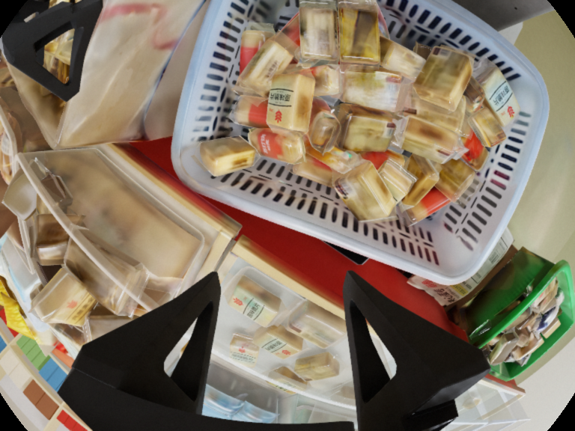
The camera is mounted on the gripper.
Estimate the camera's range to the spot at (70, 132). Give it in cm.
15.9 cm
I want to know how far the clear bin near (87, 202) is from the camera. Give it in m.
0.183 m
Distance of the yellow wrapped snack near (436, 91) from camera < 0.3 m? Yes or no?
Yes
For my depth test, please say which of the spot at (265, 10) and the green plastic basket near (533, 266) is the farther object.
The green plastic basket near (533, 266)
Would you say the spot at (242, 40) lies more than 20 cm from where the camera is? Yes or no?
Yes
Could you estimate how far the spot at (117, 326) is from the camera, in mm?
174 mm
